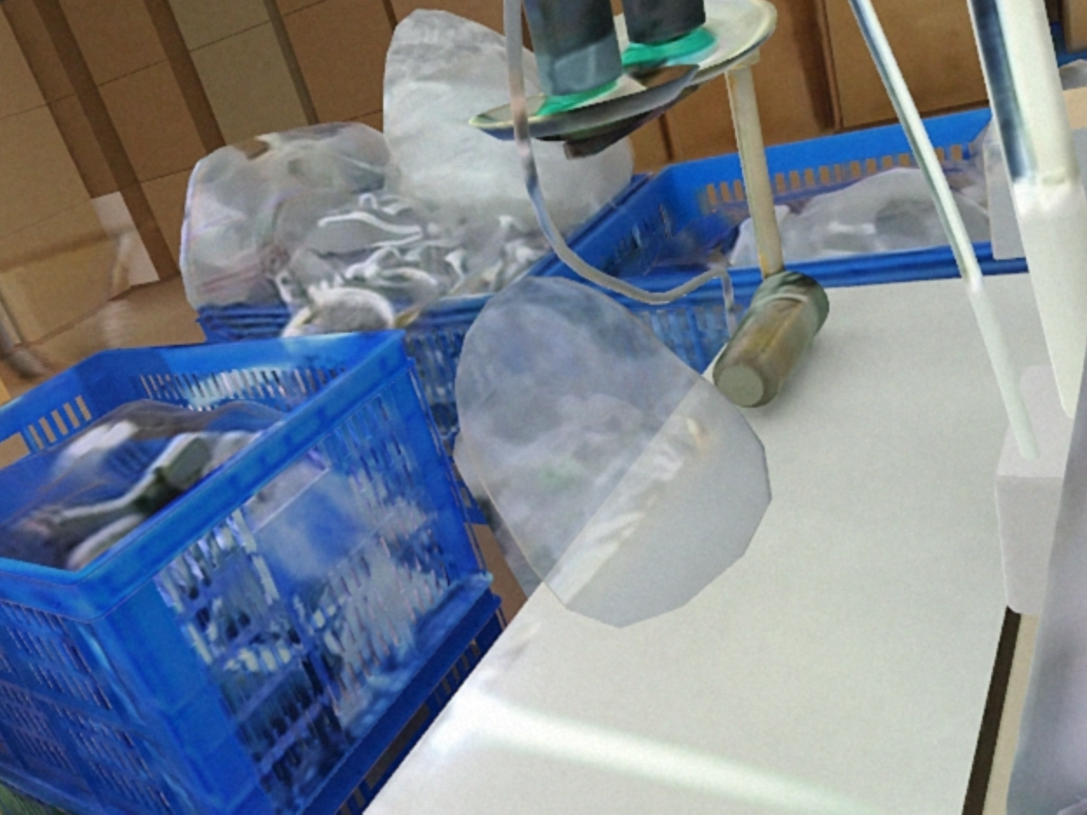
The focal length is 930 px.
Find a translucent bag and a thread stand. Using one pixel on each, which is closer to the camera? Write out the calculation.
Translucent bag: at (627, 446), depth ≈ 45.9 cm
Thread stand: at (741, 11), depth ≈ 55.8 cm
Compare the depths: 45.9 < 55.8
Answer: translucent bag
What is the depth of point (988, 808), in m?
0.308
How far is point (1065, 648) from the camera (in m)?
0.080
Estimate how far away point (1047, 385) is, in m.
0.229
